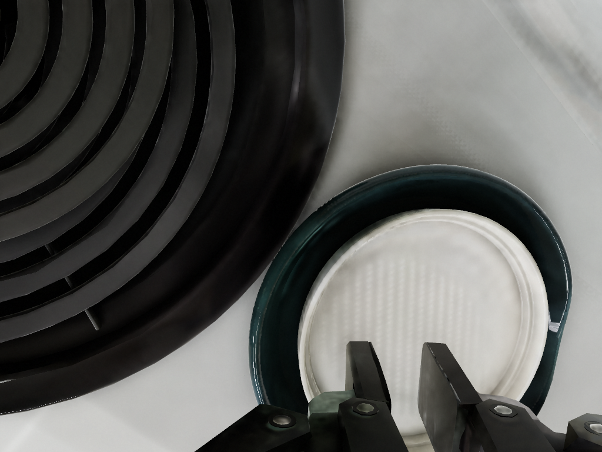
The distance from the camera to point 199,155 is 0.18 m.
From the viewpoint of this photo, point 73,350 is 0.19 m away.
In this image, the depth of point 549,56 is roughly 0.22 m.
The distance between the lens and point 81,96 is 0.21 m.
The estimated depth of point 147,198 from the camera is 0.18 m.
